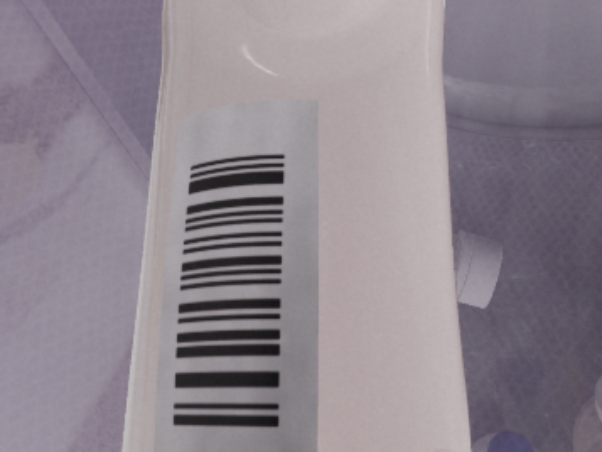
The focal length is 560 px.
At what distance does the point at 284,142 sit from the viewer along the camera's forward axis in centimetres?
7.8

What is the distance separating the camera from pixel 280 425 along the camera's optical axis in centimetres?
6.8

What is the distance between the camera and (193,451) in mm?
70

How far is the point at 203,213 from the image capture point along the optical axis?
0.08 m

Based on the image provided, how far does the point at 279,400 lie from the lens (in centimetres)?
6.8

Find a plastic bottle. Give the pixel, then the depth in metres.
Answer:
[344,284], 0.073 metres

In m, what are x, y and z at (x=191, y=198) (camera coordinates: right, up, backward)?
(-0.016, 0.004, -0.080)

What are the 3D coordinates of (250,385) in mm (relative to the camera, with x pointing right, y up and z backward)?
(-6, -19, -69)

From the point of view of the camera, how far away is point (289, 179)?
0.08 m

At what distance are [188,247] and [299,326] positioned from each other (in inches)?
0.76

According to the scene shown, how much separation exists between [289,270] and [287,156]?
16mm

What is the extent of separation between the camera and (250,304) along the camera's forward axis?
0.07 m

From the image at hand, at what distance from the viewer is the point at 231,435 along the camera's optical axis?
6.8cm
